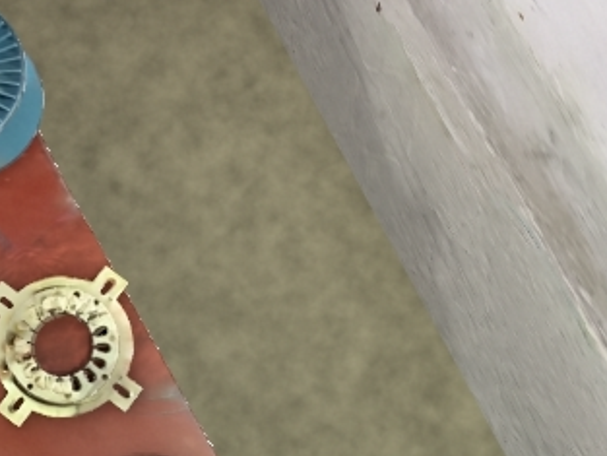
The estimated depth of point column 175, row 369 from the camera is 1.74 m.
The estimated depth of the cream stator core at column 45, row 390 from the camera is 0.97 m.
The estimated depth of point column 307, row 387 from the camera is 1.75 m.
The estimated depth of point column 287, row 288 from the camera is 1.77 m.
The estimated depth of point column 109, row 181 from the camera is 1.77 m.
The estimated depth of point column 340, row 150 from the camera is 1.80 m.
